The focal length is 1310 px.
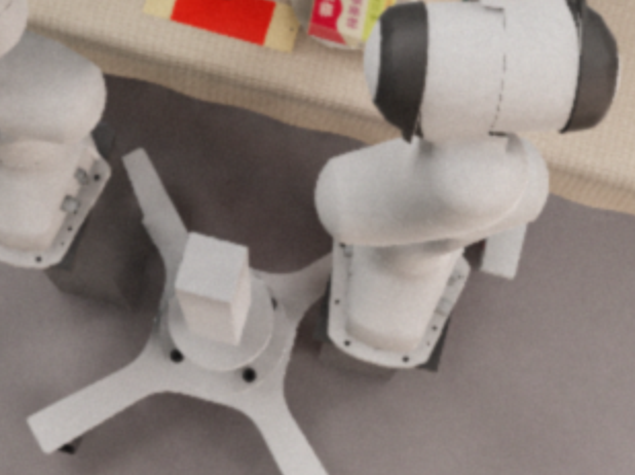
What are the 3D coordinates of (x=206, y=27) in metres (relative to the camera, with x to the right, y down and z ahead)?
(-0.154, -0.292, 1.835)

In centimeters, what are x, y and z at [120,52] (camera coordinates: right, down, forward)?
(-27.5, -25.9, 184.7)

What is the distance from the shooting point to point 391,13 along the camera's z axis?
1.093 metres

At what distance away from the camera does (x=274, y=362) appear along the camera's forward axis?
2.247 meters

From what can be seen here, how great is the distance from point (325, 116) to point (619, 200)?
436 millimetres

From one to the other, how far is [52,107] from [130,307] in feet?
3.531

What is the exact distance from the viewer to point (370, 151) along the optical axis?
4.563ft

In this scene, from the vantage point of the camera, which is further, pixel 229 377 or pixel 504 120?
pixel 229 377

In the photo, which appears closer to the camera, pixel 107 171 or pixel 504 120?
pixel 504 120

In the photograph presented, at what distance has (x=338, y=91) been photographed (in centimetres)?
182.3

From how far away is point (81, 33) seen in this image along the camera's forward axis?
1.833 m

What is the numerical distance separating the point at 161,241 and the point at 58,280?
0.207 m

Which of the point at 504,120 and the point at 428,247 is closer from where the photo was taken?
the point at 504,120

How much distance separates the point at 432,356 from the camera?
1728 millimetres

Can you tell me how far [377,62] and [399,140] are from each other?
0.899 feet

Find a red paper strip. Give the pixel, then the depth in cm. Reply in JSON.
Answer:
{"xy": [268, 17], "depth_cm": 184.0}

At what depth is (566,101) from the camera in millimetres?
1090

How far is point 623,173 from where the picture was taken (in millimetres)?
1812
